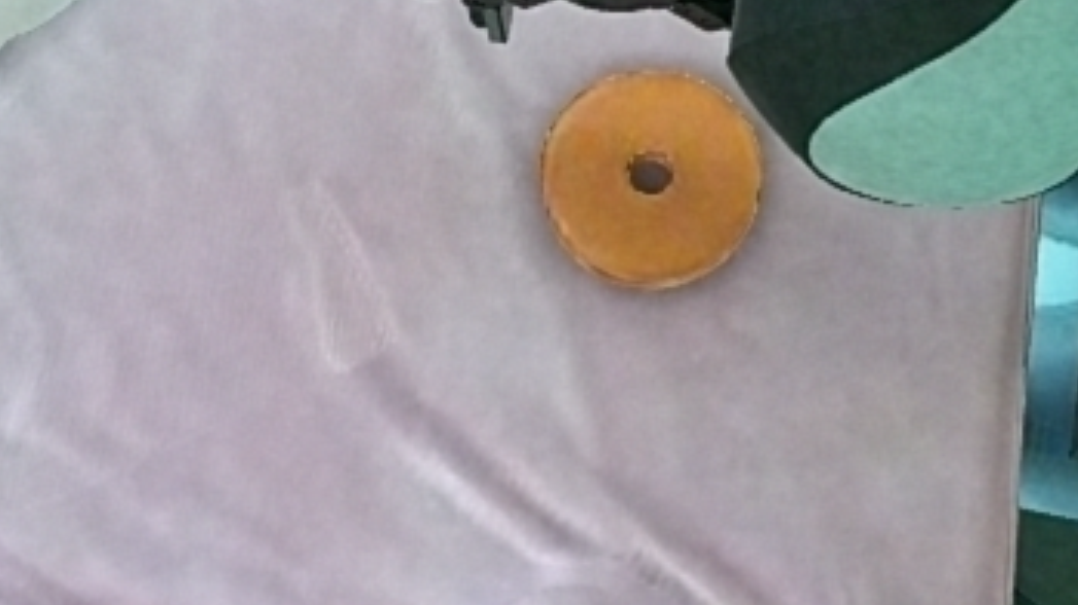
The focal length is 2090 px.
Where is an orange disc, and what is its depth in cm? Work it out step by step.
Location: (665, 223)
Opposite edges: (651, 70), (651, 290)
Size in the image = 290 - 70 = 220 px
Actual size ≈ 9.0 cm
Depth = focal length × actual size / size in the image = 2090 × 9.0 / 220 = 85.5 cm
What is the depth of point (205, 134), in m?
0.863
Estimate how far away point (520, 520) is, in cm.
80.0
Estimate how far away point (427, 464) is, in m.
0.810
